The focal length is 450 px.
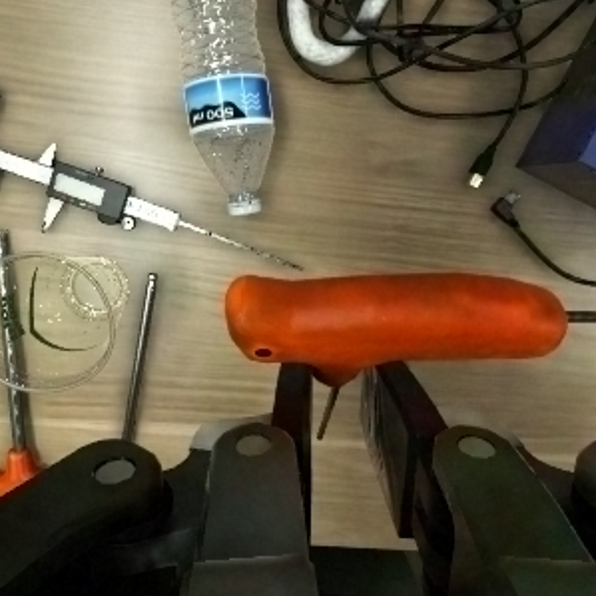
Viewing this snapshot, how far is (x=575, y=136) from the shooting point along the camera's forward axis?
1.087ft

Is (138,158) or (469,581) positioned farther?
(138,158)

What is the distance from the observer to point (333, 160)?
0.383 meters

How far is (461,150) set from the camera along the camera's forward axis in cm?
38.9

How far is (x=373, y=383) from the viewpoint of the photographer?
0.095 m

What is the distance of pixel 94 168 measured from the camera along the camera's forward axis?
0.368 meters

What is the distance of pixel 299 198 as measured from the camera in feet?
1.274

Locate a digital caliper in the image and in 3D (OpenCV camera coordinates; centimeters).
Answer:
(78, 194), at (-17.9, -8.7, 35.9)

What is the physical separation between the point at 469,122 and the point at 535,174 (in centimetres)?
7.2

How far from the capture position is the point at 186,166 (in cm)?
37.4

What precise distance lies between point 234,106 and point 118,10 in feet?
0.462

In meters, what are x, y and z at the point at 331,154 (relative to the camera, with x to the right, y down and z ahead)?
(0.028, -0.126, 0.381)

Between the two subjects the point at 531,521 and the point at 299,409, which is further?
the point at 299,409

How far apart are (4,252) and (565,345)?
510 mm

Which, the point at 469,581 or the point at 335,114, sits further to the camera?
the point at 335,114

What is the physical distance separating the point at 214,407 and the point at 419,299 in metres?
0.379

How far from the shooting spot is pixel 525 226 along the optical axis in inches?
16.18

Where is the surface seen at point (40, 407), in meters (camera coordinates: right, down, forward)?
(-0.235, 0.097, 0.416)
